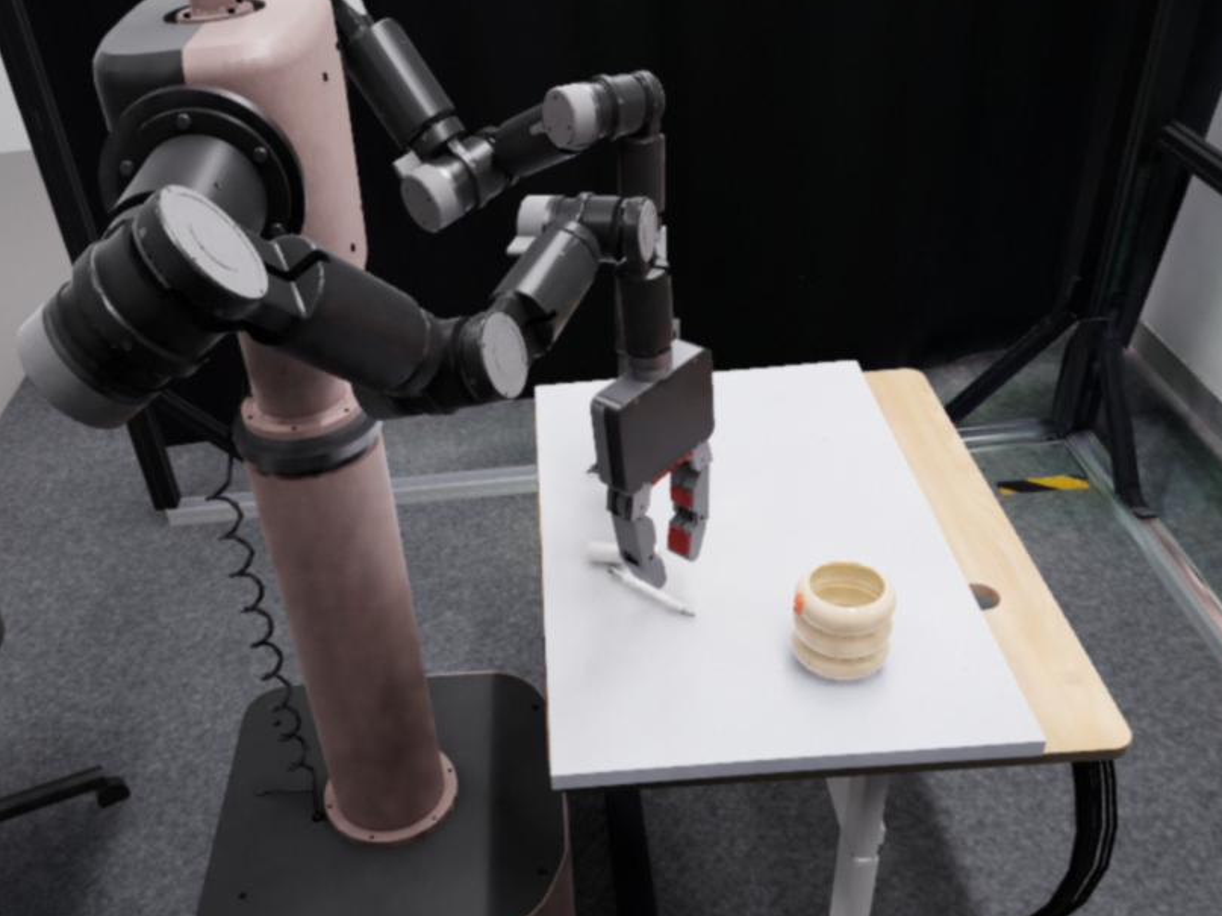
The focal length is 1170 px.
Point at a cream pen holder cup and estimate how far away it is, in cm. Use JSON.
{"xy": [839, 638], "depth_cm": 121.9}
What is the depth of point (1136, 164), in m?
2.235
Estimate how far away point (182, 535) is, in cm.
267.4
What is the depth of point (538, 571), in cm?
244.8
